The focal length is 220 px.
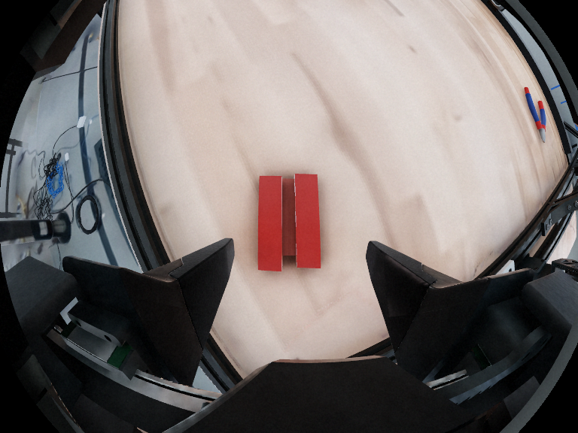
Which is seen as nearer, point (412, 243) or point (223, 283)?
point (223, 283)

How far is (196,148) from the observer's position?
0.164 m

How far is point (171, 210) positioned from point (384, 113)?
0.201 metres

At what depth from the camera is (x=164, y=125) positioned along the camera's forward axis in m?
0.163

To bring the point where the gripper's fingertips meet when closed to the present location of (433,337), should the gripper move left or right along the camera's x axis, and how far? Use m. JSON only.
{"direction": "right", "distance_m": 0.039}

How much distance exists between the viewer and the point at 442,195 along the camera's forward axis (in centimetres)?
16.6

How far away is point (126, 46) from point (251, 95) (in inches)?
8.24

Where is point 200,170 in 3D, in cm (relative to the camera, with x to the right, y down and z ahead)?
(-7.2, -3.8, 16.4)

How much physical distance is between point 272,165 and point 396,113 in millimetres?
122

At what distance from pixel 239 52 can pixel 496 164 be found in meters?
0.303

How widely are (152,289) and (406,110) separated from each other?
220 mm

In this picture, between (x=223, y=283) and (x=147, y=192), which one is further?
(x=147, y=192)

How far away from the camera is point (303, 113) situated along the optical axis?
164 millimetres

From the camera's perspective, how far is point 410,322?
63mm

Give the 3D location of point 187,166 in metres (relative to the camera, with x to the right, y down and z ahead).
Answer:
(-0.084, -0.042, 0.164)

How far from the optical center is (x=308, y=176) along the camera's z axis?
0.480 feet

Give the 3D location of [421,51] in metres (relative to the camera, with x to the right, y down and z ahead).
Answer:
(0.150, -0.187, 0.163)

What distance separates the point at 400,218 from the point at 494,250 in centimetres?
14.5

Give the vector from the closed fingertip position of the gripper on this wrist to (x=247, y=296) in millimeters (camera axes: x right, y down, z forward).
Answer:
(-40, 47, 56)

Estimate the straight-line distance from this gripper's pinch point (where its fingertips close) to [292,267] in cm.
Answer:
6.0

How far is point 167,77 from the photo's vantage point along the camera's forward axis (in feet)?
0.533

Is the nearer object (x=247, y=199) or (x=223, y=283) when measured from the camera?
(x=223, y=283)

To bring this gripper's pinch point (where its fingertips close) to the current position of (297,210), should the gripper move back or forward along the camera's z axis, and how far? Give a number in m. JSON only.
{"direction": "forward", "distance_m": 0.036}

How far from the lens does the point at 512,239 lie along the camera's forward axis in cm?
16.7

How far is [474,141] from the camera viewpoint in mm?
165
